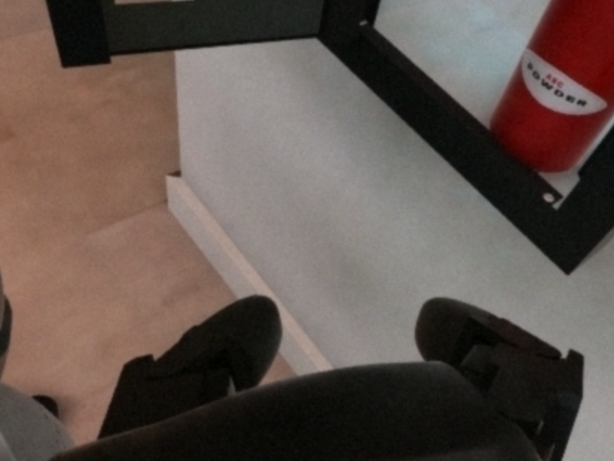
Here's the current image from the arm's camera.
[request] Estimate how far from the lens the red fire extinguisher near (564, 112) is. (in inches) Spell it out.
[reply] fifteen inches
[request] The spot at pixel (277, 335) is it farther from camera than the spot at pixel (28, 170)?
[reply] nope
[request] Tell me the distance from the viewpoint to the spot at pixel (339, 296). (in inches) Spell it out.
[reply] thirty-two inches
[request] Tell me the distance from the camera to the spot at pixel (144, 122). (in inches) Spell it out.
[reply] fifty-three inches
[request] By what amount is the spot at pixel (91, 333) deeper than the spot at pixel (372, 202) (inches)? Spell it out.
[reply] fifteen inches
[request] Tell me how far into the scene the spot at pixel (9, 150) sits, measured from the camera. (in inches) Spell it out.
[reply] forty-nine inches
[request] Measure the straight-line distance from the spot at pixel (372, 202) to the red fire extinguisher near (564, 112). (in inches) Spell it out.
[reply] twelve inches
